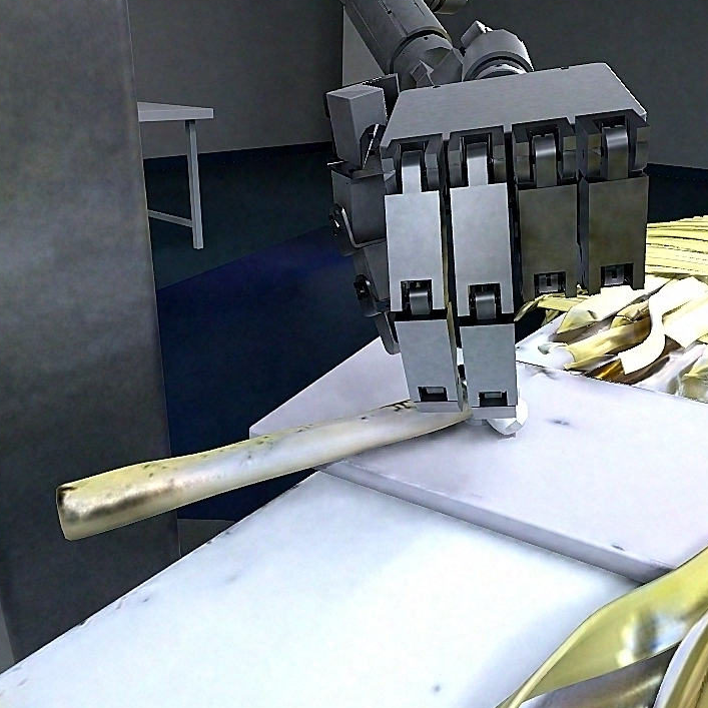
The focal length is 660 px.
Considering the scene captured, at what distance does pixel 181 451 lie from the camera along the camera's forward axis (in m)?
1.858

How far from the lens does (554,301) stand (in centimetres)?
69.7

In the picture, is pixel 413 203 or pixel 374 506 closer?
pixel 413 203

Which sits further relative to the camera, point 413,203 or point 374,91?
point 374,91

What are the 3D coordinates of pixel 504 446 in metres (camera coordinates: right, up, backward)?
(0.093, -0.057, -0.410)

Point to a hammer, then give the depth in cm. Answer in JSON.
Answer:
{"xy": [210, 473], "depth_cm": 35.0}

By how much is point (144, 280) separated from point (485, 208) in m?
0.272

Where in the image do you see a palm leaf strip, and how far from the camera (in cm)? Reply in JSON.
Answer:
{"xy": [697, 584], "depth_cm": 29.3}

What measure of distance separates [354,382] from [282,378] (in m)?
1.833

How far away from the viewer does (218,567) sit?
0.326m

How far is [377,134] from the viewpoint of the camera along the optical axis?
38.4cm

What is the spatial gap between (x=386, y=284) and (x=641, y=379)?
0.256m

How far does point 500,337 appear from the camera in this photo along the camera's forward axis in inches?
11.95

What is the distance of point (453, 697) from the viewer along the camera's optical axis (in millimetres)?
262

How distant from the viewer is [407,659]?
279 millimetres

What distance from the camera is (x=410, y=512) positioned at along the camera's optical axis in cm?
37.0

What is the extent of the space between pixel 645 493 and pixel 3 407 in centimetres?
39.3

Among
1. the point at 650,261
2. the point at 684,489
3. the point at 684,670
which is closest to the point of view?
the point at 684,670

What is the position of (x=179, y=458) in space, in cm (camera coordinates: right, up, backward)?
(-9.3, -5.6, -35.5)
